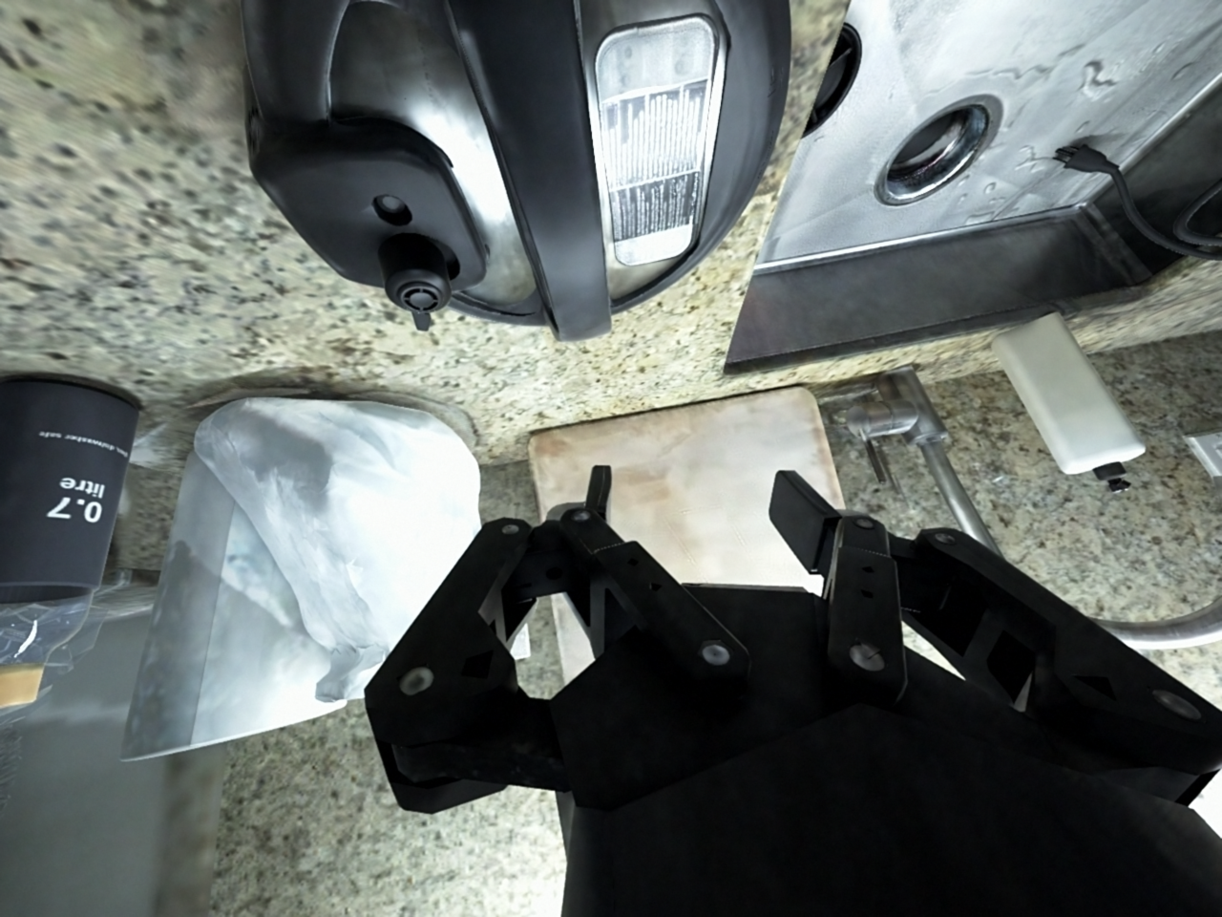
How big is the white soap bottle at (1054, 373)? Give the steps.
Physical size ≈ 17.7 cm
Opposite edges: (1026, 323), (1106, 463)
Size in pixels = √((1106 - 1026)² + (463 - 323)²) = 161 px
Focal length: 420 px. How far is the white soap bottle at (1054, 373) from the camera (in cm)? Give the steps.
Depth = focal length × physical size / size in pixels = 420 × 17.7 / 161 = 46.2 cm
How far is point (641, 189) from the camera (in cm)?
20.2
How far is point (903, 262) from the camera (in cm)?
54.4
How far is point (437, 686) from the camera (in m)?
0.069
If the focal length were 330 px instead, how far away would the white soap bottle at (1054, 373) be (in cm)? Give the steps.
Depth = focal length × physical size / size in pixels = 330 × 17.7 / 161 = 36.3 cm
